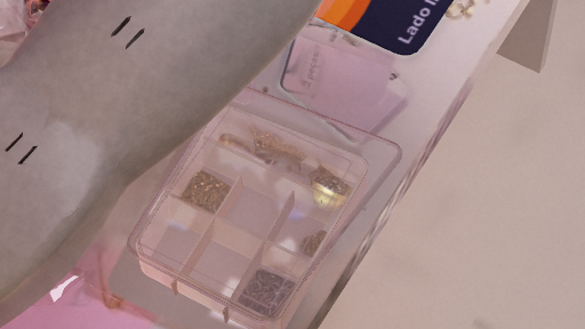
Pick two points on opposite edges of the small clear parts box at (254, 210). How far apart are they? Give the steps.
Real size ≈ 15.8 cm
Edge pixels: (195, 300), (320, 113)
Size in pixels = √((320 - 195)² + (300 - 113)²) = 225 px
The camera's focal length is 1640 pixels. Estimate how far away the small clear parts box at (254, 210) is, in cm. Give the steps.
Distance = focal length × real size / size in pixels = 1640 × 15.8 / 225 = 115.2 cm
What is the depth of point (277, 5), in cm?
80.3
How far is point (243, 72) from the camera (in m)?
0.815
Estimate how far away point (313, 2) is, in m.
0.825
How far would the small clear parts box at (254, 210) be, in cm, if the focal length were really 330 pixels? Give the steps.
Distance = focal length × real size / size in pixels = 330 × 15.8 / 225 = 23.2 cm
